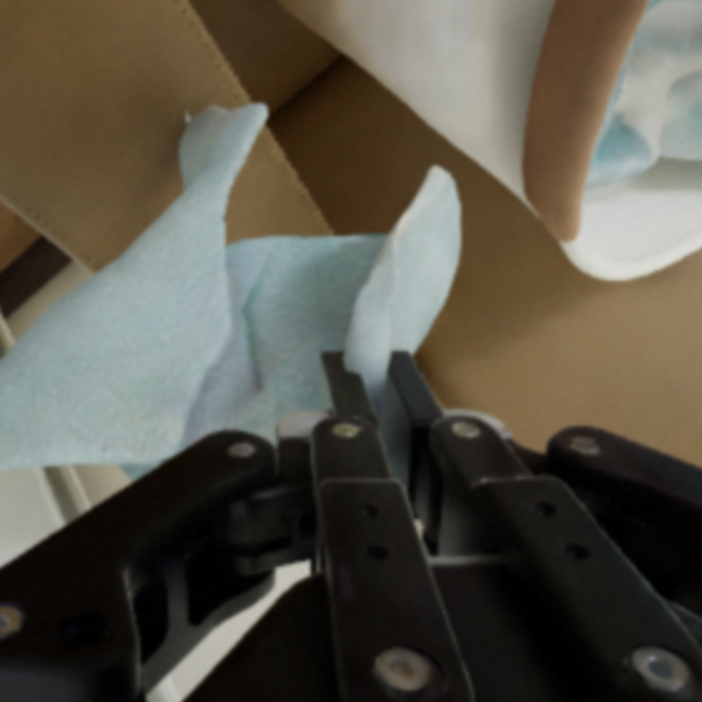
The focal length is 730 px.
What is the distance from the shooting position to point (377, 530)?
0.308ft

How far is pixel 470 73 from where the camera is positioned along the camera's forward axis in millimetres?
316

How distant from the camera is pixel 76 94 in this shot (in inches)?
9.66

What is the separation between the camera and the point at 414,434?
138mm

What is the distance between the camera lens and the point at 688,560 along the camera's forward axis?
11.6cm

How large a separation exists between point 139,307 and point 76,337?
0.063 feet

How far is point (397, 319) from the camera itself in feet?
0.61

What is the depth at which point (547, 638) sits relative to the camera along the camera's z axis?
0.09 m

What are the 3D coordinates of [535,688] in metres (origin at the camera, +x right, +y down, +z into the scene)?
(0.019, 0.036, 0.081)

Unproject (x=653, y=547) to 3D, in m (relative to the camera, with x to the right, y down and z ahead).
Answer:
(0.048, 0.032, 0.128)

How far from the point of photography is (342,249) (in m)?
0.22

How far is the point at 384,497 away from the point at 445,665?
0.03 m

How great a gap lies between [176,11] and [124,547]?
0.714 feet

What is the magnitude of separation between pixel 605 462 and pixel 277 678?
2.64 inches

